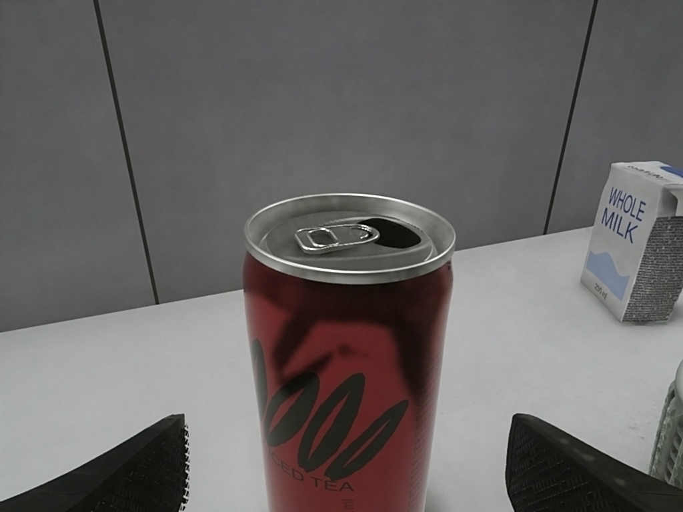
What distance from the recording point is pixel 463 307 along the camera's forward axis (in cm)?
34.7

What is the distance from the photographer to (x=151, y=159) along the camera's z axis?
31.0 cm

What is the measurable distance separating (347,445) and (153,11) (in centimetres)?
29.1

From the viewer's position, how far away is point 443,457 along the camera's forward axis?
8.67 inches

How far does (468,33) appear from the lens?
0.357 m

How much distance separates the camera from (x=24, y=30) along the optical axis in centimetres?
25.8

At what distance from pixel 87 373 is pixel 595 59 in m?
0.503

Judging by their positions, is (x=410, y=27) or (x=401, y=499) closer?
(x=401, y=499)

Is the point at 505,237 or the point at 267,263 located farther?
the point at 505,237

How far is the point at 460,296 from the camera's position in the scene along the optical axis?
36.3 cm

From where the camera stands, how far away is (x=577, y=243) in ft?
1.513

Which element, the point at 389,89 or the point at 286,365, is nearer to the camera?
the point at 286,365

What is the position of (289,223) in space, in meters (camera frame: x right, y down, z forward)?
(-0.015, -0.009, 0.123)

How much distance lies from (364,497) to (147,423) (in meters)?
0.171

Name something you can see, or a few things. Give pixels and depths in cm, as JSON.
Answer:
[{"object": "red soda can", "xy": [377, 337], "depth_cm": 9.5}]

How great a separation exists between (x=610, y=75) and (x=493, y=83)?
0.140 metres

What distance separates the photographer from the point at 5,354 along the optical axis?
29.8 centimetres

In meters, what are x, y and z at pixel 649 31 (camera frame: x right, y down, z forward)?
(0.302, -0.220, 0.422)
